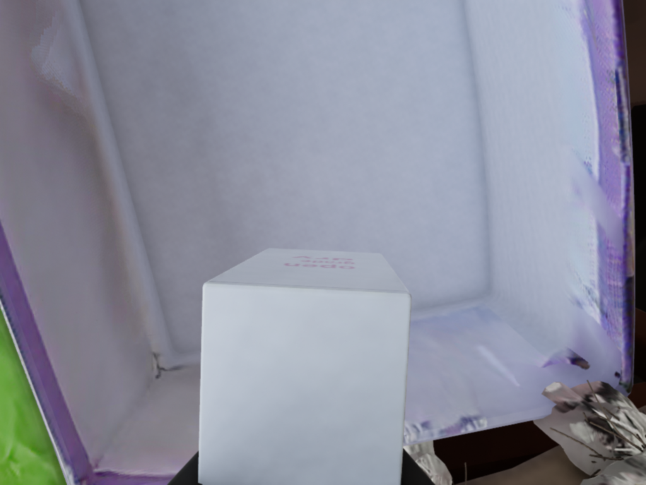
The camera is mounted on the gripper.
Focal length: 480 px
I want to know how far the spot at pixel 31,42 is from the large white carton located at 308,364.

24.6 cm

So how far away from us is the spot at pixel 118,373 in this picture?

25.9 cm

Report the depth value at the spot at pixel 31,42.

23.8 cm

